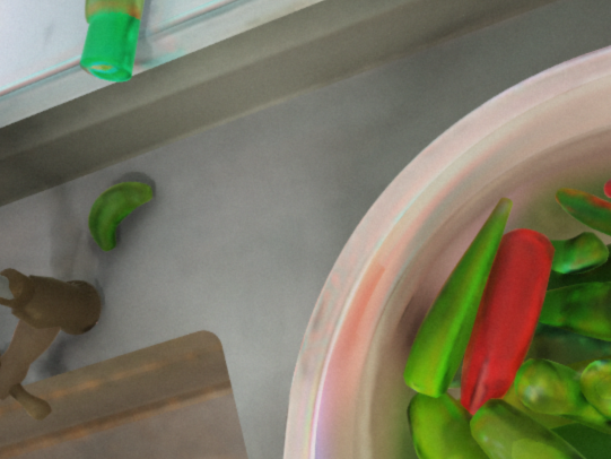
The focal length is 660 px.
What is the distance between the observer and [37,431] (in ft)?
1.726

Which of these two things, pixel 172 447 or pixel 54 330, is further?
pixel 172 447

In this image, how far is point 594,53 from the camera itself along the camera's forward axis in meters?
0.220

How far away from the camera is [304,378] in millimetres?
216

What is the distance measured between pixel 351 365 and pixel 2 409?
0.279 meters

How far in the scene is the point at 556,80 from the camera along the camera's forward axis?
22.0 cm

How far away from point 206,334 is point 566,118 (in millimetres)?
215

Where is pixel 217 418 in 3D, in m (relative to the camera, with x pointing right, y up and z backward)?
(-0.071, -0.153, -0.530)

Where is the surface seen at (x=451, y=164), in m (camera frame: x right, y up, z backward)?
(0.049, 0.022, -0.221)

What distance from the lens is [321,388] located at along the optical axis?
0.697 ft

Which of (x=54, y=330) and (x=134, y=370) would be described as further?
(x=134, y=370)

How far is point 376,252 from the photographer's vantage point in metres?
0.220

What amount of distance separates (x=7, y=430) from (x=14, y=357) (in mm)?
193

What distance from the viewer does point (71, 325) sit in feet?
1.125

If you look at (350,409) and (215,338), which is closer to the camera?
(350,409)

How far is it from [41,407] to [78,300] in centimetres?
5.6

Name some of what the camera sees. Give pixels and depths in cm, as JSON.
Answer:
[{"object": "brown tap handle", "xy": [38, 408], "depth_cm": 32.4}, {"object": "brown branched fitting", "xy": [80, 305], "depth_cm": 34.2}]

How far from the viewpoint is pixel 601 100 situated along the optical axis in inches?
9.03
